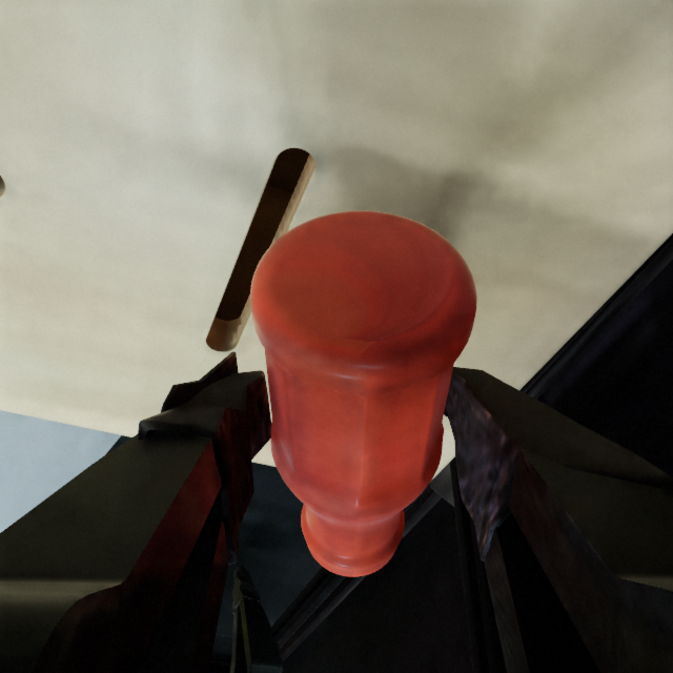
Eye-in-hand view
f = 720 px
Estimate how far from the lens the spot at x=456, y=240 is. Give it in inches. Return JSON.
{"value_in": 5.6}
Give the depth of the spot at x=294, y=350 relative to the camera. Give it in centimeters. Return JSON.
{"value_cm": 8.6}
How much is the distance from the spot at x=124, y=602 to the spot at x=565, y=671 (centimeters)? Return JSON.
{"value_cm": 5.4}
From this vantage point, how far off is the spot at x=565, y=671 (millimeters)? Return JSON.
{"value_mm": 87}
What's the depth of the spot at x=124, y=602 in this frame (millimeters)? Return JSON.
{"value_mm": 65}
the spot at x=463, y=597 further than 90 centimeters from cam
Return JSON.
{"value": false}
